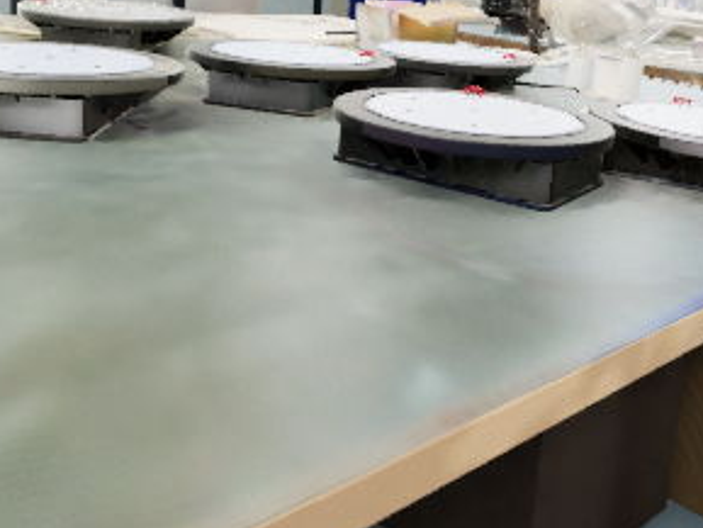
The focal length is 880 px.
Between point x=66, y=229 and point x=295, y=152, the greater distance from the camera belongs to point x=295, y=152.
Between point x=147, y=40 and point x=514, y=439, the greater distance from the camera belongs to point x=147, y=40.
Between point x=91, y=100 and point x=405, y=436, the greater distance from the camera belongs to point x=91, y=100.
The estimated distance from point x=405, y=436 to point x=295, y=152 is 15.4 inches.
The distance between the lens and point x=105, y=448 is 11.2 inches.
